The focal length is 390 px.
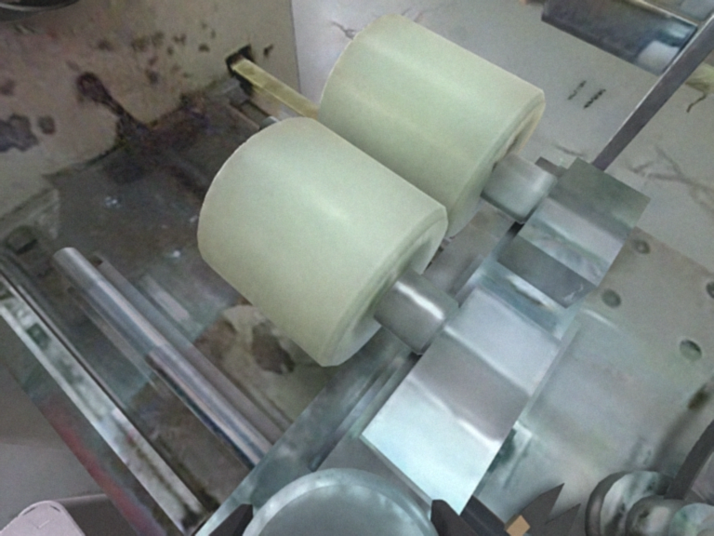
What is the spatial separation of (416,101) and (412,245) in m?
0.06

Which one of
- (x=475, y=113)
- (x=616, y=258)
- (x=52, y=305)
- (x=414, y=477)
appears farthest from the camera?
(x=52, y=305)

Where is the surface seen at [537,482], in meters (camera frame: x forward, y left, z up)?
(0.232, -0.108, -0.128)

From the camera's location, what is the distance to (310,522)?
0.252 ft

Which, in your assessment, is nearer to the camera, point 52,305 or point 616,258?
point 616,258

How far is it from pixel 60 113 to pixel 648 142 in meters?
1.78

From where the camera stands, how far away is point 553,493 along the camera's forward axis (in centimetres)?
22.5

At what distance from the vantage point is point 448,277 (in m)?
0.29

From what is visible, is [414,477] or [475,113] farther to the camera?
[475,113]

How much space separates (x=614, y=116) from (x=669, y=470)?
5.483 feet

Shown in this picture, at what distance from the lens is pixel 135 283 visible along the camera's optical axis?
14.76 inches

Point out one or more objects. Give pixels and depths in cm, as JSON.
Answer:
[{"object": "weathered rail", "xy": [33, 351], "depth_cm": 33.2}, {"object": "metal guide rail", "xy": [244, 426], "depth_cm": 27.9}]

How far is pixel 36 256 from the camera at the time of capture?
38.3 cm

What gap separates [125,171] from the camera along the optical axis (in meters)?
0.44

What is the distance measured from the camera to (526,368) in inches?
4.67

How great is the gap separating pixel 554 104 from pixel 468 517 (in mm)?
1730

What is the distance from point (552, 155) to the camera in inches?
55.32

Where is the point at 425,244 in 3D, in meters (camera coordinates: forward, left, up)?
(0.125, -0.022, 0.008)
